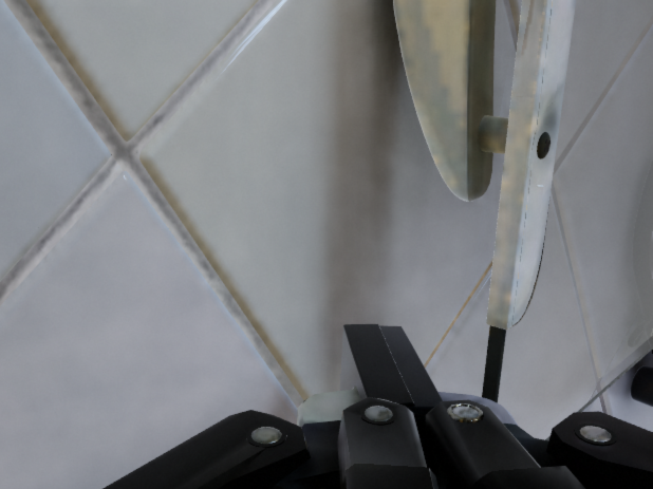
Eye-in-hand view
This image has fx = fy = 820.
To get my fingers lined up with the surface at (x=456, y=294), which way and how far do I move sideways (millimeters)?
About 31 millimeters right, I think.
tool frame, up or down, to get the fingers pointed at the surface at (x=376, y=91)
In the end effector's frame, pointing straight at the surface at (x=376, y=91) requires the gripper to move up.
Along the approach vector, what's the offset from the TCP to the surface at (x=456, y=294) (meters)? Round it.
Still 0.05 meters.
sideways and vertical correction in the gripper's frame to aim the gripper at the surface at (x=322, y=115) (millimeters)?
It's 11 millimeters left and 51 millimeters up in the gripper's frame.
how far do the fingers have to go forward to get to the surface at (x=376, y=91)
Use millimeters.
About 24 millimeters along the axis.
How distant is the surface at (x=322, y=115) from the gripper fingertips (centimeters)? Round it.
About 5 centimeters straight-line.
